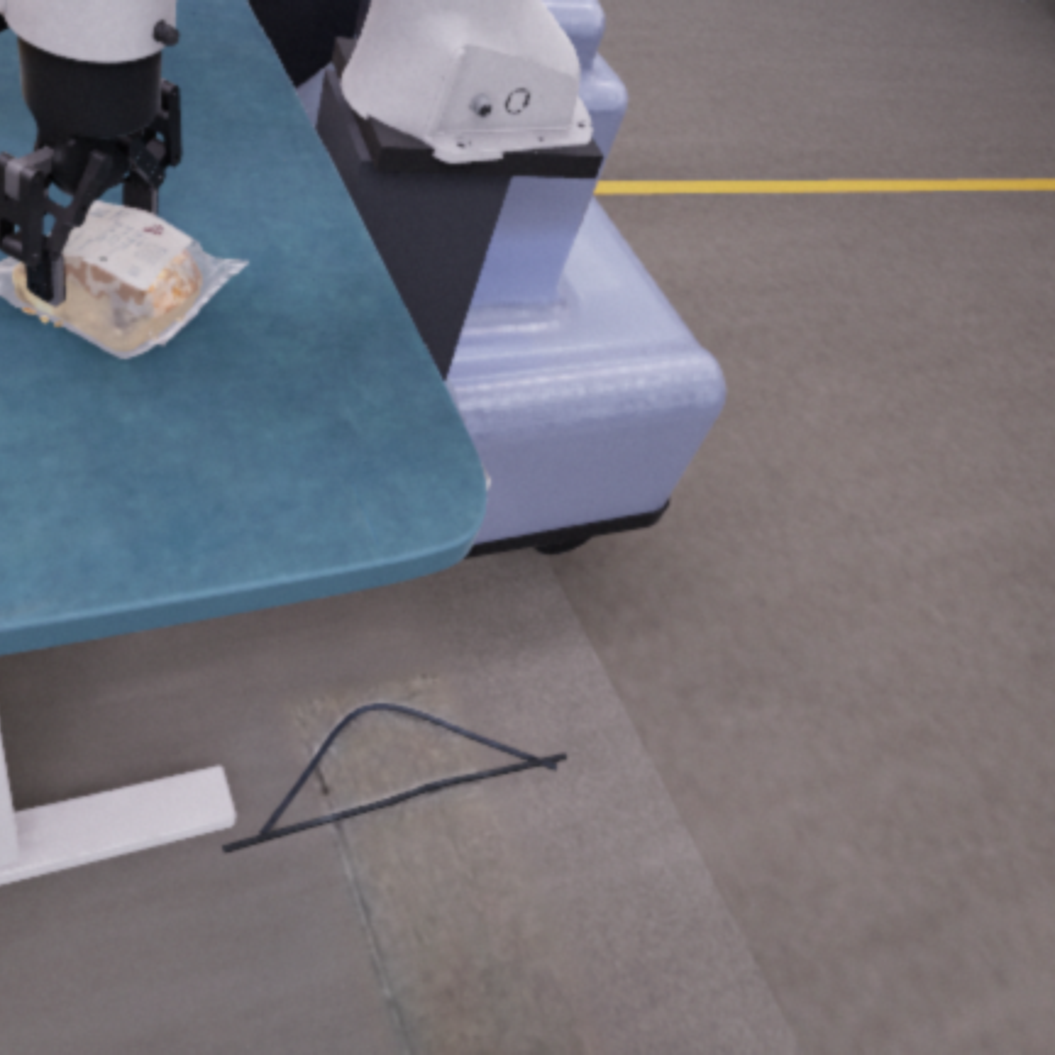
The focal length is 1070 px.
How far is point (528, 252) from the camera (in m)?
1.298
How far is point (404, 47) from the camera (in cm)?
84.9
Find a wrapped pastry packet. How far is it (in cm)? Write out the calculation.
Location: (133, 252)
Edges: (59, 326), (120, 205)
Span in pixels = sqrt((120 - 59)^2 + (326 - 205)^2) = 136 px
Actual span ≈ 8.7 cm
Distance = focal length * actual span / span in pixels = 1070 * 8.7 / 136 = 68.4 cm
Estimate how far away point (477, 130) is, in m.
0.901
